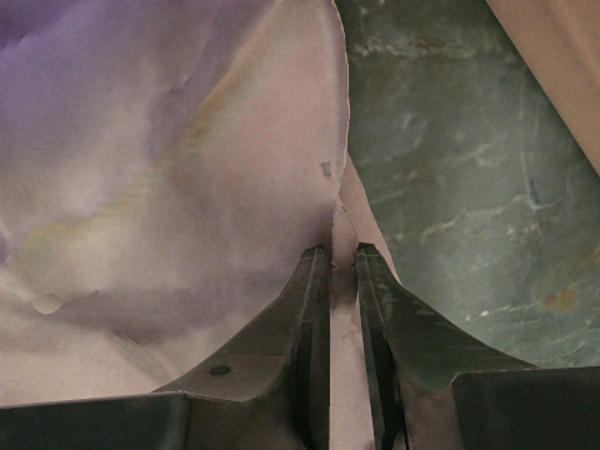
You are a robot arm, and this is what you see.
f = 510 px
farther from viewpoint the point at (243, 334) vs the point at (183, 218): The point at (183, 218).
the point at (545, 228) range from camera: 18.8 centimetres.
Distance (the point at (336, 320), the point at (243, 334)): 7.1 centimetres.
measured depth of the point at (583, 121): 15.3 centimetres.
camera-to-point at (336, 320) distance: 15.9 centimetres.
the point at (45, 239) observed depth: 13.8 centimetres.
